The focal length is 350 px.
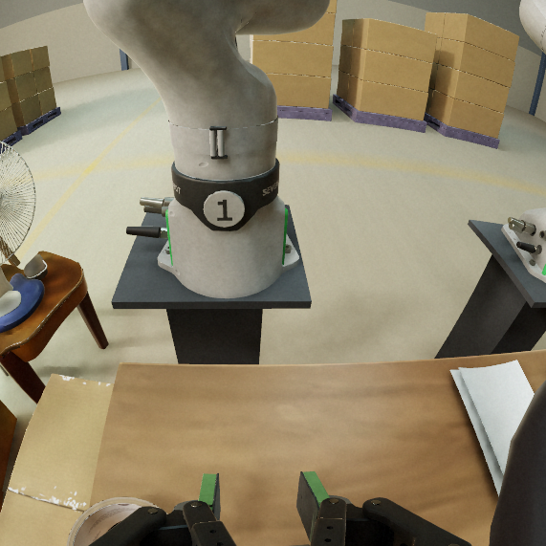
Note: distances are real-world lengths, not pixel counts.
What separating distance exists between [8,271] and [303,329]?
112.6cm

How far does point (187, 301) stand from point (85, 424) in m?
0.353

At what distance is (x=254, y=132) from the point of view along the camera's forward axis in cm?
30.4

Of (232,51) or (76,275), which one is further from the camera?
(76,275)

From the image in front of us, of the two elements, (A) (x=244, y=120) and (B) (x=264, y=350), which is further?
(B) (x=264, y=350)

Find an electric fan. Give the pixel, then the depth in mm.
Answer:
[0, 302], 772 mm

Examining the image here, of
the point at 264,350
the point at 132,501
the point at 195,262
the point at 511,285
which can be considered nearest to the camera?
the point at 132,501

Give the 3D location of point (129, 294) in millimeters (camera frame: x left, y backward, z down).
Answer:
(174, -396, 24)

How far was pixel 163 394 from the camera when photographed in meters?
0.307

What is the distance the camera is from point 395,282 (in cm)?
161.9

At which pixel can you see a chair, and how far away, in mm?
(64, 295), 870 mm

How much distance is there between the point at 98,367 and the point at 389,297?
1.268 m

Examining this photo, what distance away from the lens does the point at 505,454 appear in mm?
260

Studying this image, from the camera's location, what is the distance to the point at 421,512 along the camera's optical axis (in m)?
0.230

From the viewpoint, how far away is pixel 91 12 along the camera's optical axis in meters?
0.189

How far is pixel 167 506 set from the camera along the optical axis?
0.224m

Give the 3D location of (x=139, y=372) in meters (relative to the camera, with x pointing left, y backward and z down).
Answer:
(0.135, -0.324, 0.100)

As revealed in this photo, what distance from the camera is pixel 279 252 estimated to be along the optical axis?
0.420 metres

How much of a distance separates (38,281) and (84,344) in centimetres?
43.5
